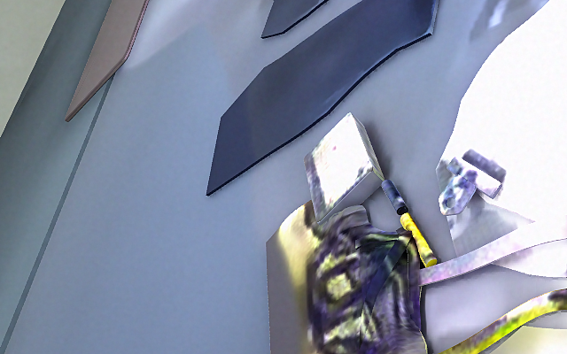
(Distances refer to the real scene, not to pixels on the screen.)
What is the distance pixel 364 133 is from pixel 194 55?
0.740m

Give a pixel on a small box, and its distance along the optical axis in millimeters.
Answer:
[342,173], 693 millimeters

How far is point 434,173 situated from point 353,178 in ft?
0.319

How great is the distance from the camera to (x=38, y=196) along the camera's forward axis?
1.950 m

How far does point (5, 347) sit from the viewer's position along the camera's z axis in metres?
1.558

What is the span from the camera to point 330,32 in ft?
2.959

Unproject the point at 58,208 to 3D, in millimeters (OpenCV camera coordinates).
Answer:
(-646, 90, 1715)

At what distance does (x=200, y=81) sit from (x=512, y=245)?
88.3cm

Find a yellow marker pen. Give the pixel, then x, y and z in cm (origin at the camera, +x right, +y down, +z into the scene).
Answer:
[422,245], at (13.3, 6.6, 57.2)

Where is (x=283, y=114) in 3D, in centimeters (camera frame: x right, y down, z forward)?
(-0.1, -9.5, 90.7)

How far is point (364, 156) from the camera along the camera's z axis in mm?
674

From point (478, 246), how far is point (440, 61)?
0.248m

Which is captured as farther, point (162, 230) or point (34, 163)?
point (34, 163)

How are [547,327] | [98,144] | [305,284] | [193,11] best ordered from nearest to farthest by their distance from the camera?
[547,327] < [305,284] < [193,11] < [98,144]

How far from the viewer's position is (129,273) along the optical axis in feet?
3.638

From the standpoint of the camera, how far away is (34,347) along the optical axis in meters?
1.346

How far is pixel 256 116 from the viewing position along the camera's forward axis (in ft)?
3.192

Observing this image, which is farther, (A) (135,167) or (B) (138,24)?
(B) (138,24)

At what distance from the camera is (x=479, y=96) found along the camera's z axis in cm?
60.4

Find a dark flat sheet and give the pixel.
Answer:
[293,93]

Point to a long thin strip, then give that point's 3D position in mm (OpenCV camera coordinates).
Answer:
(523, 240), at (195, 52, 486)
